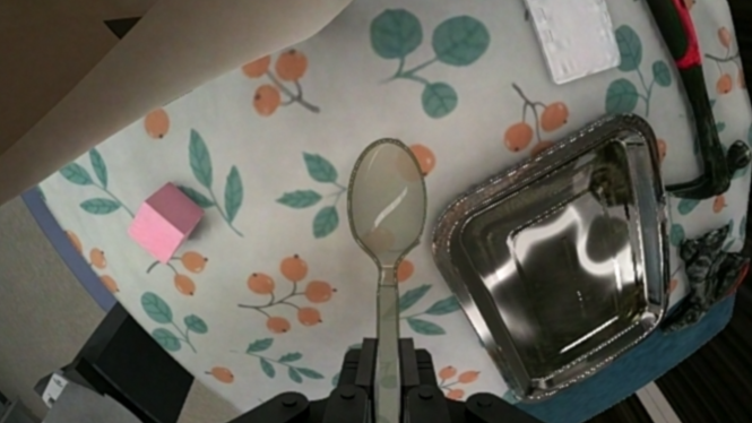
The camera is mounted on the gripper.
How far is the rectangular tray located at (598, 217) beyond where the jaws currently end, along the gripper axis in centimetres? Digits only. Answer: 11.9
Along the gripper frame's vertical axis, how far is the pink cube from where the gripper points in centimetres? Digits only. Use signs: + is down. Answer: -4.9
Can you tell me the distance from the gripper's fingers to the dark grey glove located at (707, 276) in centimetres? Digits only. Answer: 36.6
Along the approach vector, what's the offset from the TCP to the pink cube in centimetres? Digits only. Answer: 7.3
How should I move — left/right, up/down — so the gripper aims at the rectangular tray in centimetres? Digits only. Count right and down as positive. Answer: 16.5, -3.9
Should the TCP slide left or right to align with the pink cube? Answer: left
